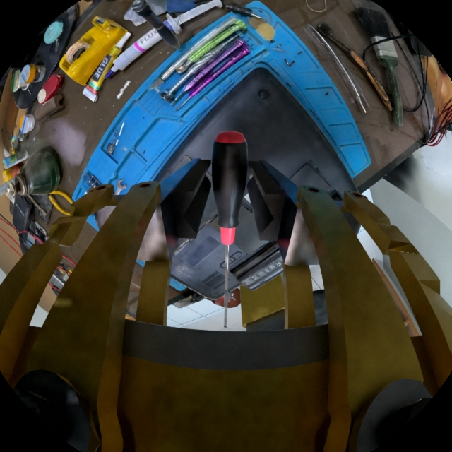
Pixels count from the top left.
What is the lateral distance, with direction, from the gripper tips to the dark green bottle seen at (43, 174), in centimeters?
Left: 30.0 cm
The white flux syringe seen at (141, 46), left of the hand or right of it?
Left
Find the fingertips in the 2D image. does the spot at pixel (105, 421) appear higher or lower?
Lower
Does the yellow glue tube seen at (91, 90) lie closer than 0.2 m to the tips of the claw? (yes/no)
No
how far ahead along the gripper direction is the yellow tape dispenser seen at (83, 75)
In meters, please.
Approximately 0.091 m
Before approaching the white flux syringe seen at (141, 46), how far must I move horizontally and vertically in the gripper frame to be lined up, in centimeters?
Left: 10.7 cm, up: 15.5 cm
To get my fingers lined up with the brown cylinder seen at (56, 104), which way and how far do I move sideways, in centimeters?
Left: 26.1 cm
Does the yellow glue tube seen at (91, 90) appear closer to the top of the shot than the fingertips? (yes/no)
Yes
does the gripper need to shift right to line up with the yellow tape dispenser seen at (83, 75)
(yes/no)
No
